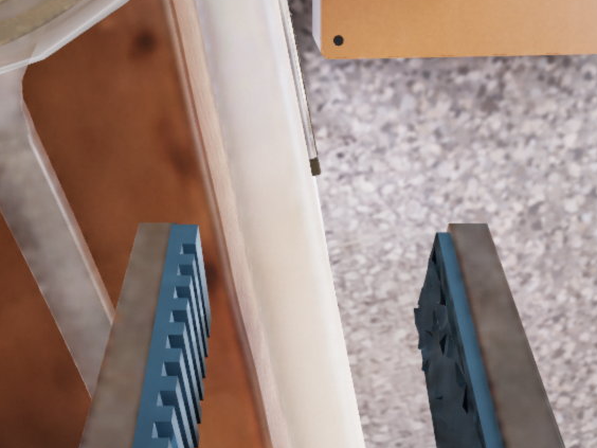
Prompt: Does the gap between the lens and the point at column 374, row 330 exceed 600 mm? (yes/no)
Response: yes

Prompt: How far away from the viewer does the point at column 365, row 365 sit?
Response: roughly 1199 mm

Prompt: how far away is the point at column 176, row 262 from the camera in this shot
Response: roughly 91 mm

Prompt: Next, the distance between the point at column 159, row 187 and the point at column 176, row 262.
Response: roughly 71 mm

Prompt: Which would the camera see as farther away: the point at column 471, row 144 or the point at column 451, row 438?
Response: the point at column 471, row 144

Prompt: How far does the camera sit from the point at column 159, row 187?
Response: roughly 159 mm

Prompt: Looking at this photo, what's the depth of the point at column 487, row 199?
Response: roughly 1085 mm

